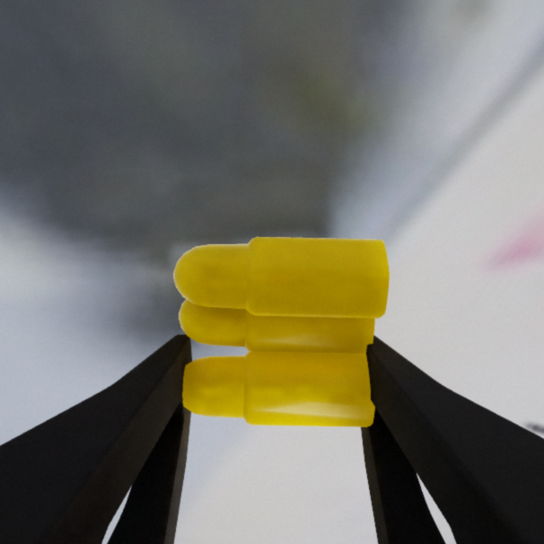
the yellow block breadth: 3.8cm
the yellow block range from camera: 10.6cm
